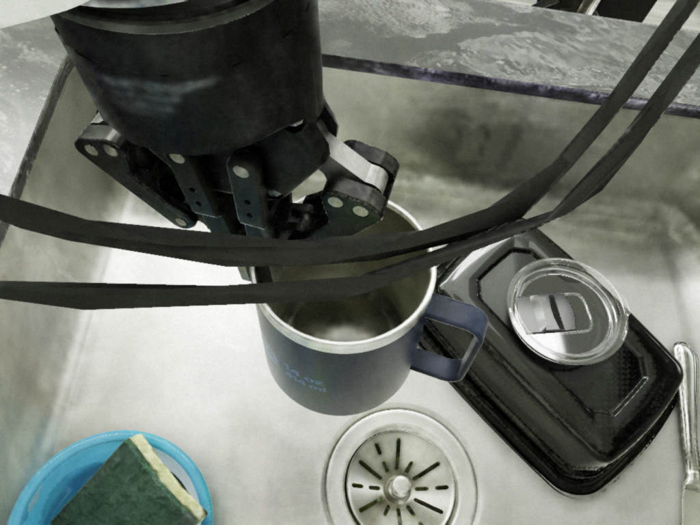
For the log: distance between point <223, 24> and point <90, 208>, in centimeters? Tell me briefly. Around 37.1 centimetres, point to point.
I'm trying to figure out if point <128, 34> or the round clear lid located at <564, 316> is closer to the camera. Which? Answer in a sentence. That's point <128, 34>.
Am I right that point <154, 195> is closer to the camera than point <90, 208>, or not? yes
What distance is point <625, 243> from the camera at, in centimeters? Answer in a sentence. It's 55.0 centimetres away.
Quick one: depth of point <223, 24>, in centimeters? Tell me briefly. Roughly 14.1 centimetres from the viewpoint.
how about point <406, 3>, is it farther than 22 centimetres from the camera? yes
